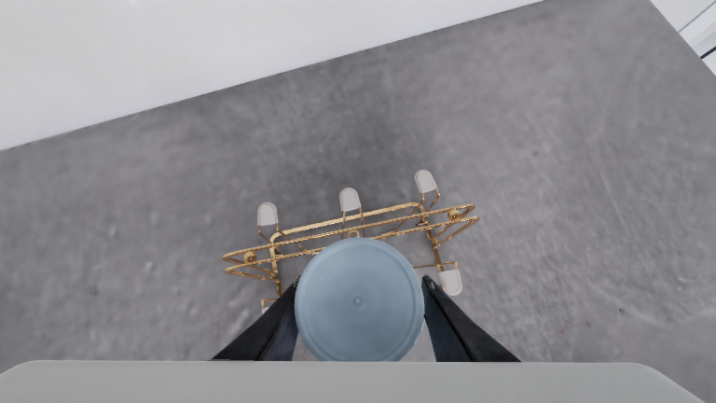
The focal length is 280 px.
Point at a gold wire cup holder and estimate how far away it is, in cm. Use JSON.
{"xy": [348, 201], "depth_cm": 28.4}
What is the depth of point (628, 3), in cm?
54.4
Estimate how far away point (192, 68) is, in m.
0.442
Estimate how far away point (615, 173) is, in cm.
44.3
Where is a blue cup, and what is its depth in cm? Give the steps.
Location: (354, 294)
Edge pixels: (294, 299), (424, 299)
Apparent size = 424 - 294 = 130 px
Physical size: about 5.7 cm
Depth = focal length * physical size / apparent size = 280 * 5.7 / 130 = 12.3 cm
